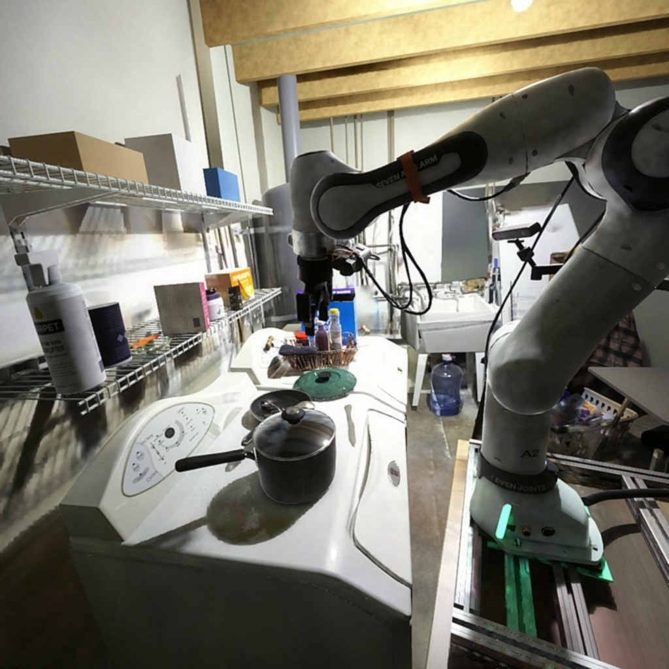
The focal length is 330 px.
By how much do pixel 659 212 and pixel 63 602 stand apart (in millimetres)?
1498

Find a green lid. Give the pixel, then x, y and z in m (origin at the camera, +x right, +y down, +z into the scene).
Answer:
[313, 382], at (-0.080, 0.182, 1.260)

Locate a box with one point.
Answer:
(172,305)

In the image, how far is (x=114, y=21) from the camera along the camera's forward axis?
1086 millimetres

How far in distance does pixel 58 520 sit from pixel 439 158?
1208 millimetres

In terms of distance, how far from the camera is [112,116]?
3.510ft

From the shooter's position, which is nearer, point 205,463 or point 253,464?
point 205,463

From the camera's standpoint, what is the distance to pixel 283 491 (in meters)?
0.709

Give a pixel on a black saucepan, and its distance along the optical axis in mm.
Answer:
(311, 471), 702 mm

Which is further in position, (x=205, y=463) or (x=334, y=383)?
(x=334, y=383)

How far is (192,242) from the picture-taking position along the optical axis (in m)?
1.512

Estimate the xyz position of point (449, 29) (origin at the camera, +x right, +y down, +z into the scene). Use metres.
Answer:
(0.605, -1.598, 1.745)

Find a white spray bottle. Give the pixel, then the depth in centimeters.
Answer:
[56, 319], 57.2 centimeters

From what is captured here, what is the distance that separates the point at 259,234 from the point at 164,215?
106.9 cm

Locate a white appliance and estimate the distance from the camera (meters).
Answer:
(394, 556), 0.661 meters

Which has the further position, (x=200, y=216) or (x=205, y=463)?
(x=200, y=216)

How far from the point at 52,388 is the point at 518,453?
3.578 feet

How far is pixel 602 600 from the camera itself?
1.811 ft

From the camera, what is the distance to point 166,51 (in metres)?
1.349

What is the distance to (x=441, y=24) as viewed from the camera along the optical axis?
1.745m

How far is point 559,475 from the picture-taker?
0.826 metres

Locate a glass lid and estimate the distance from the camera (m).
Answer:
(292, 436), 0.721 m

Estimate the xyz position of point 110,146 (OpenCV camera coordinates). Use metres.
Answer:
(-0.549, -0.459, 0.814)
